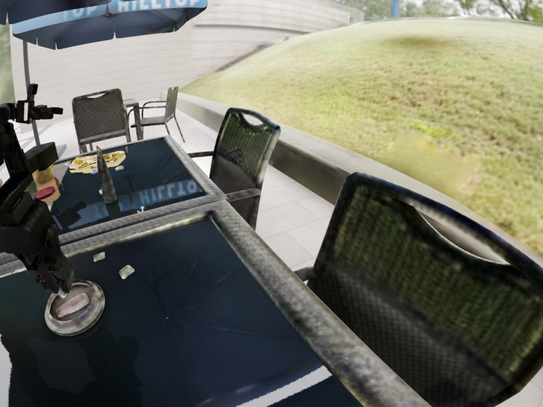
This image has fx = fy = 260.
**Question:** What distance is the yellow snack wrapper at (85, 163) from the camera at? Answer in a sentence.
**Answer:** From the viewpoint of this photo, the yellow snack wrapper at (85, 163) is 0.870 m away.

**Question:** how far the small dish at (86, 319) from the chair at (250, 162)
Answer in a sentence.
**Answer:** Going straight from the small dish at (86, 319) to the chair at (250, 162) covers 0.768 m.

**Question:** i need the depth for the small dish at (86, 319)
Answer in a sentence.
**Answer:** The depth of the small dish at (86, 319) is 0.306 m.

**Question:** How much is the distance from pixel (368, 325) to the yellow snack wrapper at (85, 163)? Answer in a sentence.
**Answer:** As the crow flies, pixel (368, 325) to the yellow snack wrapper at (85, 163) is 1.099 m.

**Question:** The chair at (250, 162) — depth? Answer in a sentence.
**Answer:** In camera coordinates, the chair at (250, 162) has a depth of 0.970 m.

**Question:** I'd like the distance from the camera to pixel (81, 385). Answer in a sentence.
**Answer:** The scene depth at pixel (81, 385) is 0.224 m.

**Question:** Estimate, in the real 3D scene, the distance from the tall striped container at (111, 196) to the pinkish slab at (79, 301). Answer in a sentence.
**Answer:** A string stretched from the tall striped container at (111, 196) to the pinkish slab at (79, 301) would measure 0.369 m.

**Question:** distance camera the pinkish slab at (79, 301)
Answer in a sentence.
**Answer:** The range from the camera to the pinkish slab at (79, 301) is 0.337 m.

